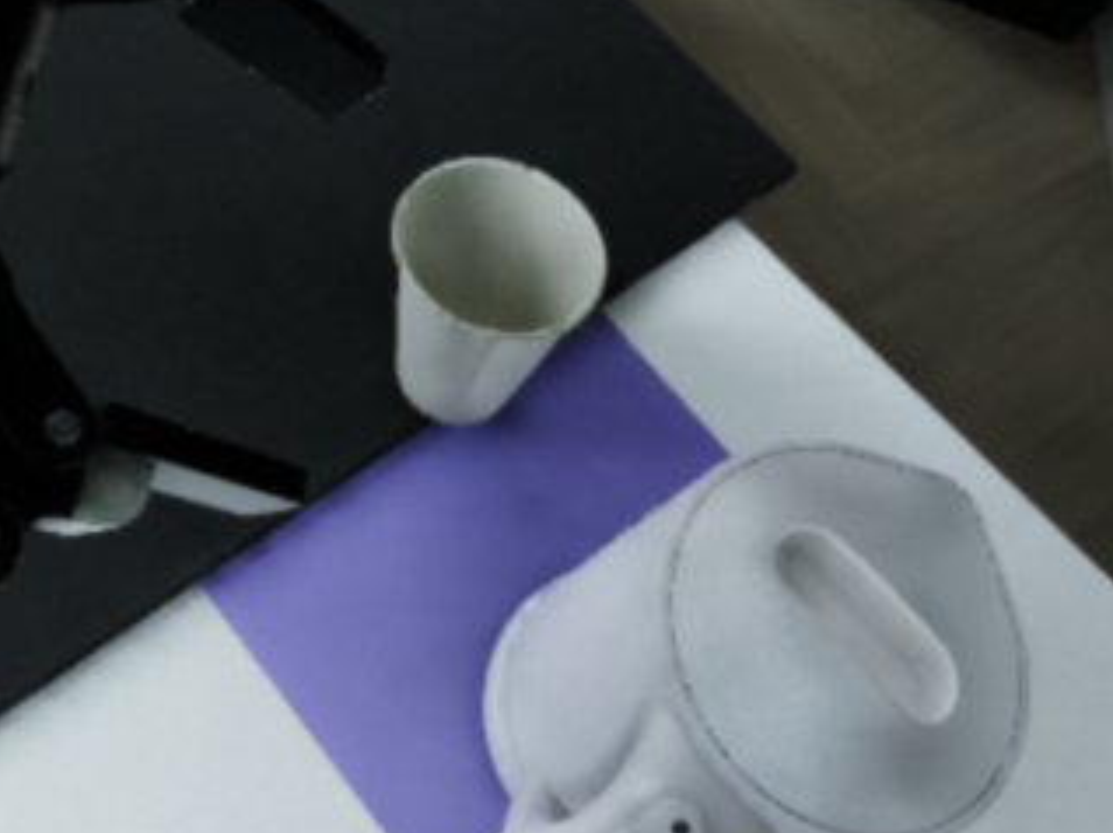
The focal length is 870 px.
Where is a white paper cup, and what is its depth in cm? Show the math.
Position in the image: (505, 260)
Edges: (494, 157), (506, 401)
Span in pixels = √((506 - 494)² + (401 - 157)²) = 244 px
Physical span ≈ 10.8 cm
Distance from the camera = focal length × physical span / span in pixels = 870 × 10.8 / 244 = 38.5 cm
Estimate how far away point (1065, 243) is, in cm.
174.2
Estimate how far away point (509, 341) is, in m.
0.34
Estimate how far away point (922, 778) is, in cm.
23.2
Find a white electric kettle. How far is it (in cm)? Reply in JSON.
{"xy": [736, 670], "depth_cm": 23.1}
